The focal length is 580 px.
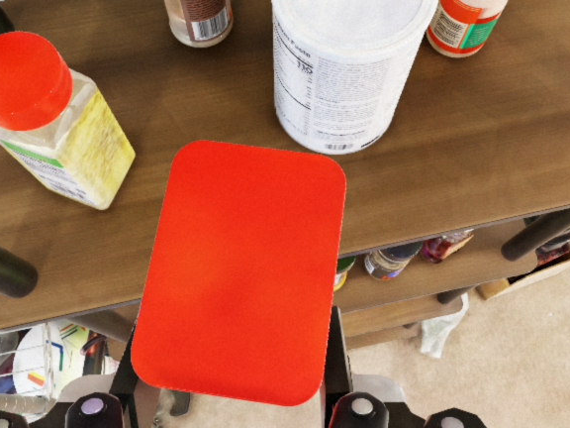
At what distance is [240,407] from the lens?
141.8 cm

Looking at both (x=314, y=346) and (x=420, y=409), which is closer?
(x=314, y=346)

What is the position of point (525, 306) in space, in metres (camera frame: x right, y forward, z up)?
(0.632, 1.516, -0.243)

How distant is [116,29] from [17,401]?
47.1 centimetres

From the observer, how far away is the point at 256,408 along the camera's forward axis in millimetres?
1417

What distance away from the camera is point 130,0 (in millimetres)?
517

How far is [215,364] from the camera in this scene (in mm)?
135

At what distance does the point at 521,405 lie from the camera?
142.6 centimetres

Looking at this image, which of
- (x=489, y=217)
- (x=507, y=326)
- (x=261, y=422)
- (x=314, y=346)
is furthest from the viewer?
(x=507, y=326)

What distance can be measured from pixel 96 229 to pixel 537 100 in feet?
1.24

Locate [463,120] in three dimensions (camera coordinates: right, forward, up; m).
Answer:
(0.149, 0.481, 0.078)

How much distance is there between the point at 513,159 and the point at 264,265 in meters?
0.38

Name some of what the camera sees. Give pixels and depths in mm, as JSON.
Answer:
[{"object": "white round canister", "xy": [329, 123], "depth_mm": 421}]

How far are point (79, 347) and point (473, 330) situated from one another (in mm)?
968

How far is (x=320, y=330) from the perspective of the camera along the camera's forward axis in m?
0.14

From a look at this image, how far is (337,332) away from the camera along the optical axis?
15.4 centimetres

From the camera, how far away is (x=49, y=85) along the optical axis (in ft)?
1.06

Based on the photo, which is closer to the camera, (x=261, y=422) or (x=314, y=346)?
(x=314, y=346)
